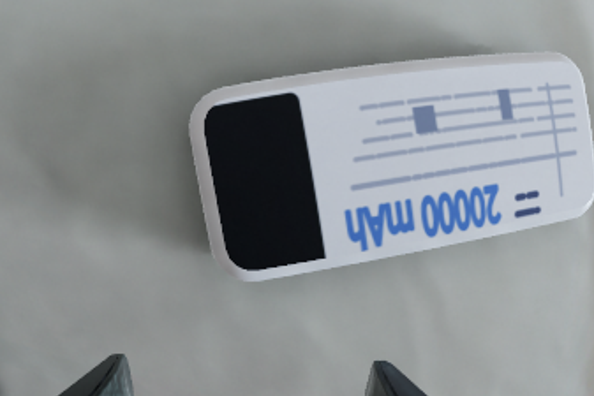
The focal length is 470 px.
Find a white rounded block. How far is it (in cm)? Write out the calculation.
Pixel: (279, 215)
Opposite edges: (378, 65), (412, 253)
Apparent span = √((412 - 378)² + (253 - 65)²) = 191 px
Physical span ≈ 6.5 cm
Depth = focal length × physical span / apparent span = 470 × 6.5 / 191 = 16.0 cm
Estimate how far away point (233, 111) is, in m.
0.147
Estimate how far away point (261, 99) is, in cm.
14.7
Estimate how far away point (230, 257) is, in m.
0.154
